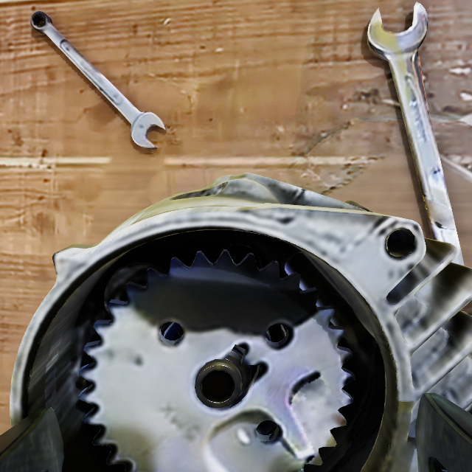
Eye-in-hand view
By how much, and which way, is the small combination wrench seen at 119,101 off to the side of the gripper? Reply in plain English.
The lateral shift required before the jaws line up with the small combination wrench seen at 119,101 is 0.063 meters left.

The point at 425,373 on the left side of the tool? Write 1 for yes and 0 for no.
0

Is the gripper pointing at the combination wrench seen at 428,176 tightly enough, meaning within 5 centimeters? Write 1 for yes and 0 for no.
0

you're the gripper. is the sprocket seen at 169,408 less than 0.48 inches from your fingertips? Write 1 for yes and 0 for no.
0

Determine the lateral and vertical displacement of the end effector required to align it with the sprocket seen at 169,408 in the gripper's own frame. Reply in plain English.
The alignment correction needed for the sprocket seen at 169,408 in the end effector's frame is 0.017 meters left and 0.011 meters down.

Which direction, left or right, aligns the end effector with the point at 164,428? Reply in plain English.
The point at 164,428 is positioned to the gripper's left.

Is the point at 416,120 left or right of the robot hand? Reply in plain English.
Relative to my fingers, the point at 416,120 is on my right.

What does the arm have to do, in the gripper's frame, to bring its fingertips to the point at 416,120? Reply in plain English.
In the end effector's own frame, reaching the point at 416,120 takes a move of 0.093 meters right, 0.047 meters up and 0.146 meters forward.

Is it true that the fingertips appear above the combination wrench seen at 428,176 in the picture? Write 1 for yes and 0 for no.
0.

